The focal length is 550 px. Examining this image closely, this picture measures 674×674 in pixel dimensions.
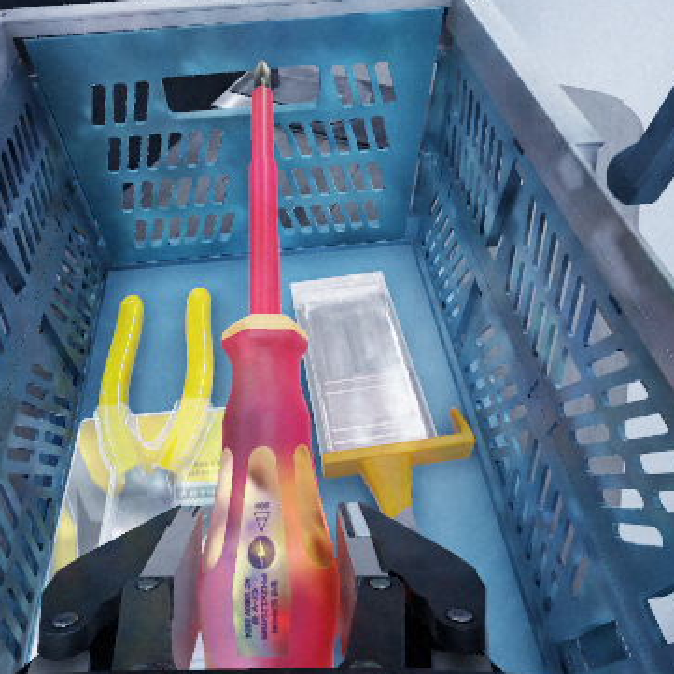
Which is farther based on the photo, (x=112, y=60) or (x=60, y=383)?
(x=60, y=383)

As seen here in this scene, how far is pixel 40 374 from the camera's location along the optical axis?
27.6cm

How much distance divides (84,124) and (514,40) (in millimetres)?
180

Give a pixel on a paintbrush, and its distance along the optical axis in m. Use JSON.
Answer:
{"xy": [370, 368], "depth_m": 0.261}

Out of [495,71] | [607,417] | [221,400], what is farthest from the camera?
[221,400]

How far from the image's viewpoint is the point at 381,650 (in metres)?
0.085

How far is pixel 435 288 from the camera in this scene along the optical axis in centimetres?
29.5

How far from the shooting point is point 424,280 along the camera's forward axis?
304 millimetres

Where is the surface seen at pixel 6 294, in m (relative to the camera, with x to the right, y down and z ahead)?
(-0.120, -0.016, 0.188)

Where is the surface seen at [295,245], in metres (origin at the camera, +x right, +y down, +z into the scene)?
(-0.025, -0.055, 0.312)

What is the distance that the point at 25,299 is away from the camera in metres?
0.203

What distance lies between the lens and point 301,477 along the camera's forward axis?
0.138 m

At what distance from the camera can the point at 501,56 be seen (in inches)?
6.86

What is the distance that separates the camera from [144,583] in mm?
102

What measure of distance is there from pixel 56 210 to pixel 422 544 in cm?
20.8

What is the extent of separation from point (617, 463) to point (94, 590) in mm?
229

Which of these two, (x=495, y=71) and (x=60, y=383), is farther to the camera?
(x=60, y=383)

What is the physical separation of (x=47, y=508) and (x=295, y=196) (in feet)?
0.590
